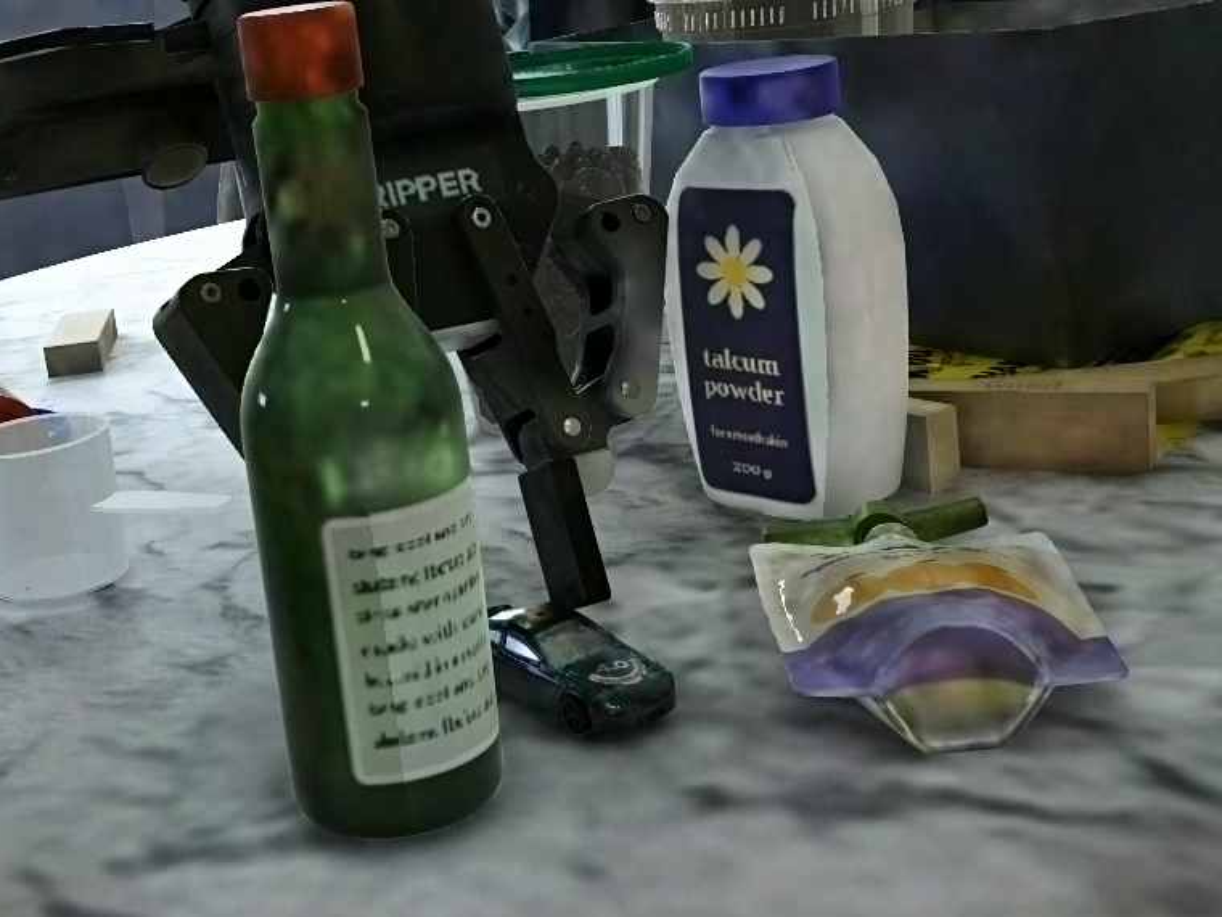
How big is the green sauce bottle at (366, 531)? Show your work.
Real size ≈ 15.7 cm
Edge pixels: (310, 98), (406, 836)
Size in the image = √((406 - 310)² + (836 - 98)²) = 744 px
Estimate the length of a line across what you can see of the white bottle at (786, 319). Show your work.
Real size ≈ 7.2 cm
Edge pixels: (669, 327), (908, 312)
Size in the image = √((908 - 669)² + (327 - 312)²) = 239 px
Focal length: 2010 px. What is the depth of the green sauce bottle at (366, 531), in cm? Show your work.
Distance = focal length · real size / size in the image = 2010 · 15.7 / 744 = 42.4 cm
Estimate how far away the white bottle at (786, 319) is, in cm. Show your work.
Distance = focal length · real size / size in the image = 2010 · 7.2 / 239 = 60.6 cm
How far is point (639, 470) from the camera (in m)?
0.67
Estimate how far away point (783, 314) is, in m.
0.58
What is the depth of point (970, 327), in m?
0.75
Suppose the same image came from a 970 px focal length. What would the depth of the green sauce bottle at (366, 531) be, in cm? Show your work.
Distance = focal length · real size / size in the image = 970 · 15.7 / 744 = 20.5 cm
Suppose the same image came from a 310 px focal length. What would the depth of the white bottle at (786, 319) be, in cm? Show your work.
Distance = focal length · real size / size in the image = 310 · 7.2 / 239 = 9.3 cm
